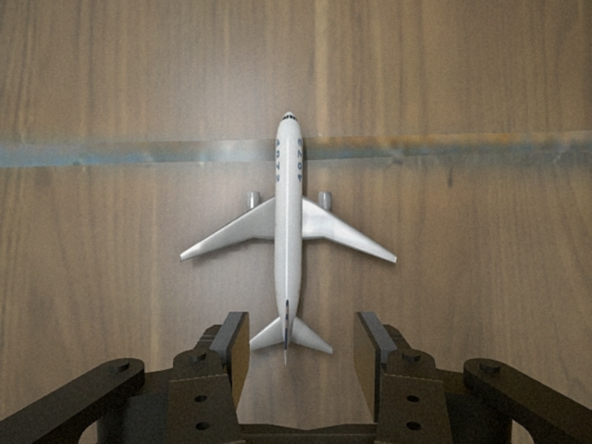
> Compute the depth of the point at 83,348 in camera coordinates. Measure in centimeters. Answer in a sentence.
The point at 83,348 appears at a camera distance of 25.5 cm.
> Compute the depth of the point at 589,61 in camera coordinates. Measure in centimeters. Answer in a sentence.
The point at 589,61 appears at a camera distance of 26.7 cm.
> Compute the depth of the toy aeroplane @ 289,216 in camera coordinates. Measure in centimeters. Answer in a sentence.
The toy aeroplane @ 289,216 appears at a camera distance of 23.7 cm.
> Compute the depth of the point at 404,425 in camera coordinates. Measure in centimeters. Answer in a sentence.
The point at 404,425 appears at a camera distance of 7.0 cm.
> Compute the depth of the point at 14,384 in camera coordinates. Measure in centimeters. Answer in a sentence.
The point at 14,384 appears at a camera distance of 25.4 cm.
